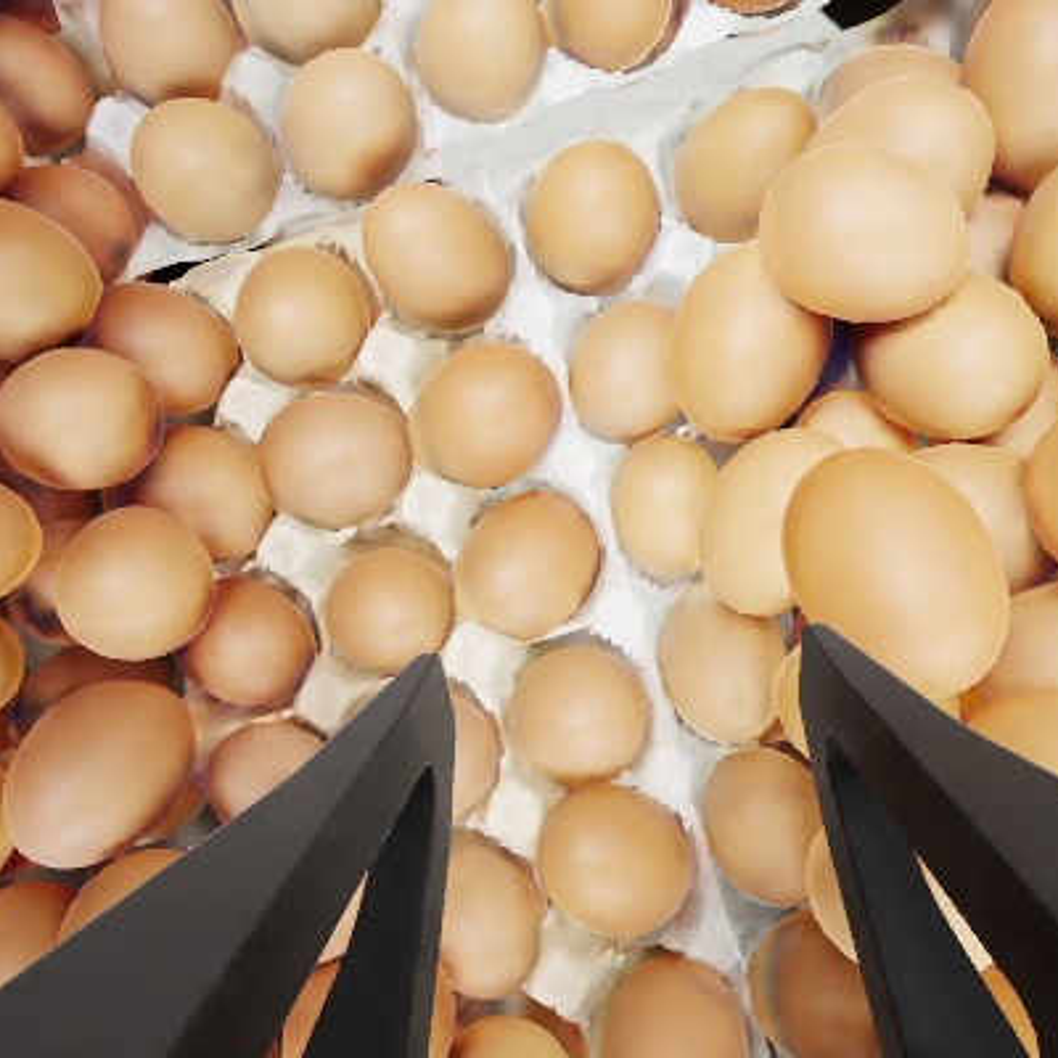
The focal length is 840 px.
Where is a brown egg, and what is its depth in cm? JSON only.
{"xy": [334, 152], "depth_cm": 26.7}
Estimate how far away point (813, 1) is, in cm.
26.4
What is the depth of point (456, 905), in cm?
24.4
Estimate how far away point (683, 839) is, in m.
0.253
